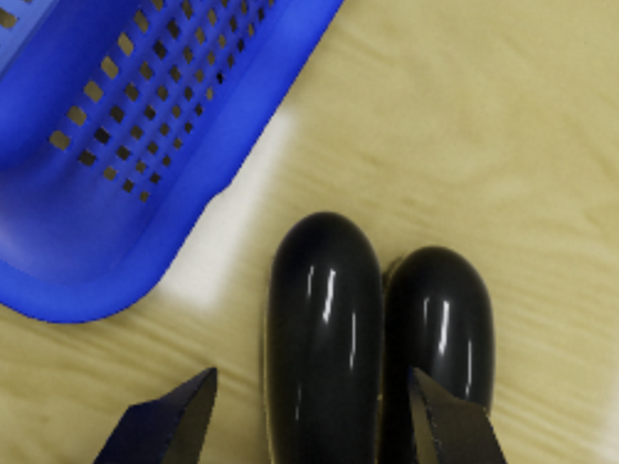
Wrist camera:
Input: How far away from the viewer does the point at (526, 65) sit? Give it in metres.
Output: 0.276
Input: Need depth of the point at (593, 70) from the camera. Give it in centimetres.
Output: 28.1
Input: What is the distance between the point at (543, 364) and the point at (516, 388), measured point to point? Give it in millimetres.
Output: 16
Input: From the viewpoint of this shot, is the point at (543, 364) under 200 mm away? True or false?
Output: False.
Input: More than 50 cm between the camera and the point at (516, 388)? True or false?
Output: False.
